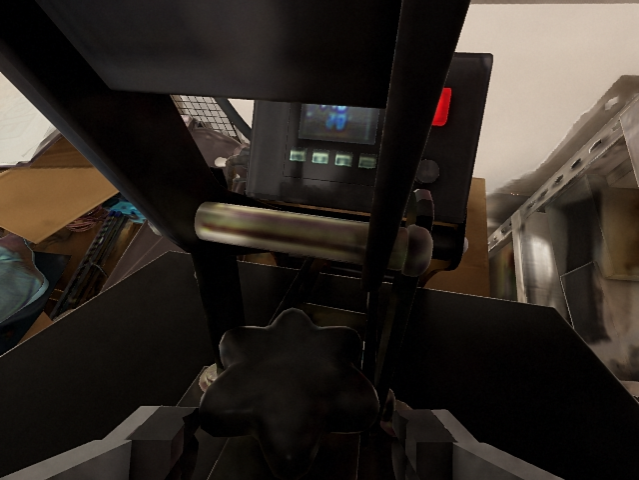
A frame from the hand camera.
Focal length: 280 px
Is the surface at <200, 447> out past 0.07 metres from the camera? Yep
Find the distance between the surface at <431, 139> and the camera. The surface at <431, 139> has a depth from the camera of 0.180 metres.
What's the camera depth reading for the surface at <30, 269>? The surface at <30, 269> lies at roughly 0.382 metres from the camera.
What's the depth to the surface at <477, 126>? The range from the camera to the surface at <477, 126> is 0.175 metres.
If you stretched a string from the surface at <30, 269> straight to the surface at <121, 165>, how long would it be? Going straight from the surface at <30, 269> to the surface at <121, 165> covers 0.486 metres.
